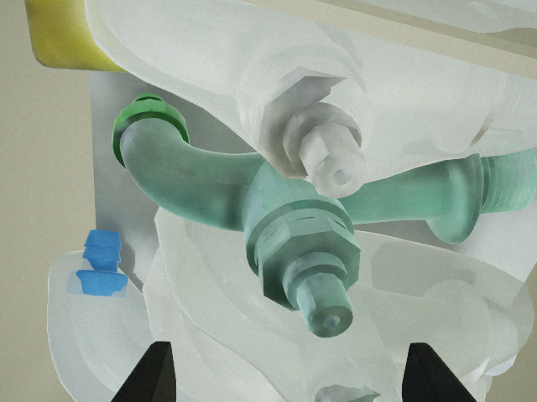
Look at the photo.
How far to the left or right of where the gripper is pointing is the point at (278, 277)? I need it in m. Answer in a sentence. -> In the left-right direction, the point at (278, 277) is displaced from the claw by 0.002 m to the left.
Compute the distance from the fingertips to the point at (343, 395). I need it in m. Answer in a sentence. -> The point at (343, 395) lies roughly 0.037 m from the fingertips.
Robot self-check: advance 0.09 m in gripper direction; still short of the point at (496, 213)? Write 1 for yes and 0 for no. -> 0
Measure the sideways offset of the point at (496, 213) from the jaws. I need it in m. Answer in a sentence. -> Laterally, the point at (496, 213) lies away from the gripper tips by 0.061 m to the right.
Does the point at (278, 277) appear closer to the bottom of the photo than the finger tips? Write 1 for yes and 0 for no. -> 0.
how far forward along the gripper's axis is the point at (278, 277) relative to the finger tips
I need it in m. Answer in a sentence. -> Measured along the approach axis, the fingertips are short of the point at (278, 277) by 0.016 m.
